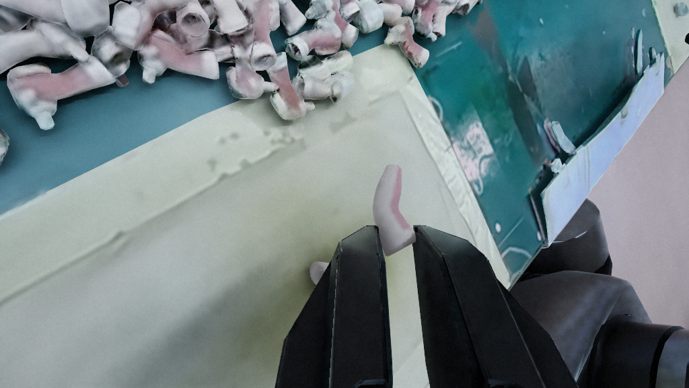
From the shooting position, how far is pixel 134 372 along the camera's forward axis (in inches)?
4.48

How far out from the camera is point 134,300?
0.12 metres

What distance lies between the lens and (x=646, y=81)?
32.3 cm

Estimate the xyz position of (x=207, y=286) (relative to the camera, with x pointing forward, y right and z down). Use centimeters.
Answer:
(12.7, -4.2, 2.9)

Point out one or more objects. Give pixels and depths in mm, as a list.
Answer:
- white strip (593, 152): 261 mm

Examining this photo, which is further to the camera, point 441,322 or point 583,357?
point 583,357

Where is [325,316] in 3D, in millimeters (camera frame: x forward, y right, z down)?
(68, -3, 20)

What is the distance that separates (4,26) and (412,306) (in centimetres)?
16.0

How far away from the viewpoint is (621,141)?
0.30 metres

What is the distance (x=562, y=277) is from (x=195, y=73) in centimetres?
28.0

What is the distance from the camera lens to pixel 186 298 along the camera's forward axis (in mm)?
123

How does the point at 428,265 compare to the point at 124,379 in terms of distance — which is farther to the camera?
the point at 124,379

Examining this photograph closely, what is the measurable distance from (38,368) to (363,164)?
0.391 feet

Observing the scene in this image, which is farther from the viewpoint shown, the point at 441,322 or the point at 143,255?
the point at 143,255

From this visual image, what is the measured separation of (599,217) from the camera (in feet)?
1.15

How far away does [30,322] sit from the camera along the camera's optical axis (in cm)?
10.2

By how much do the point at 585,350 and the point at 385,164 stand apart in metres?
0.17

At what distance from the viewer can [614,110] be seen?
30.9 centimetres
